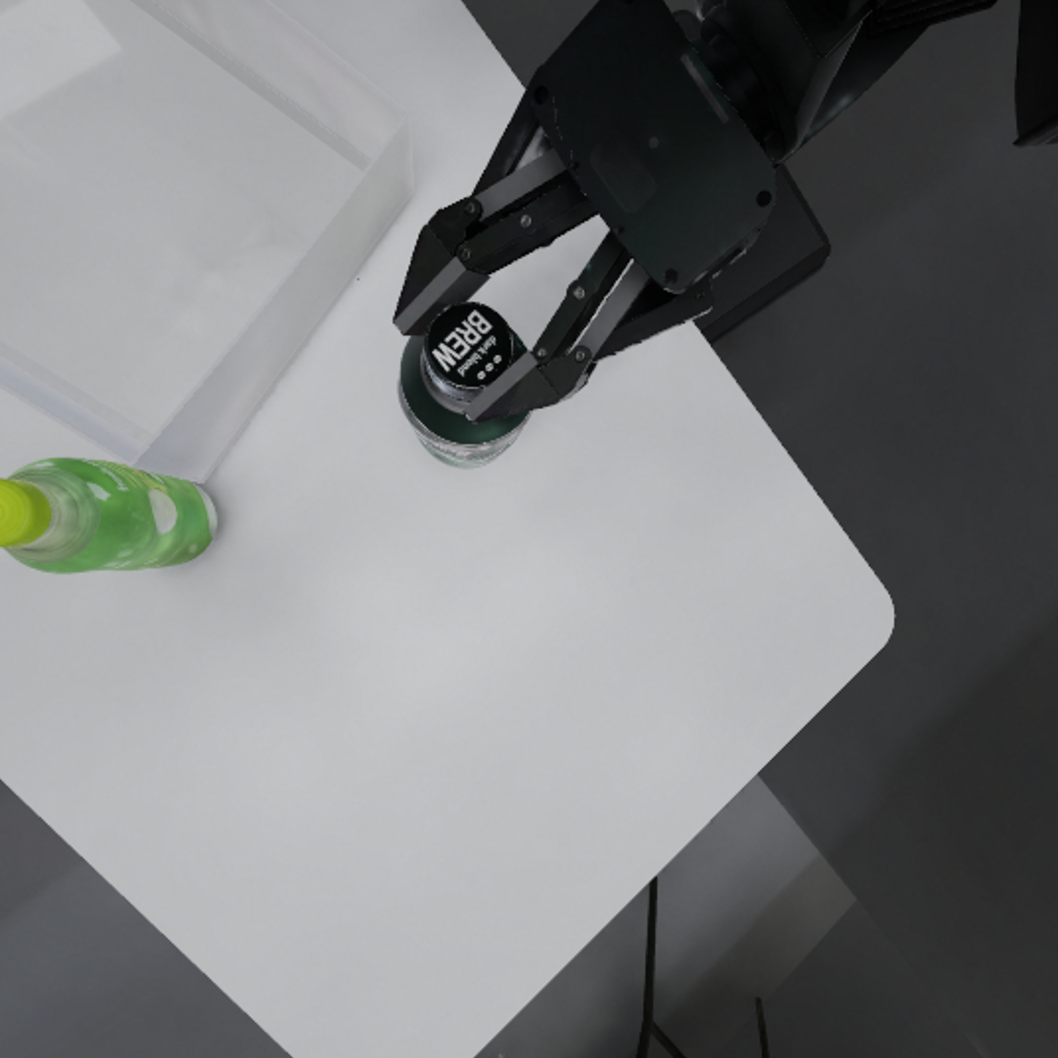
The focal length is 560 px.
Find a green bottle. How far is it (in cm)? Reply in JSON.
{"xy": [137, 524], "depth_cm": 29.3}
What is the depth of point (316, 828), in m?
0.41
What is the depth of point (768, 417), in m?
1.36
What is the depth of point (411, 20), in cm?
42.3
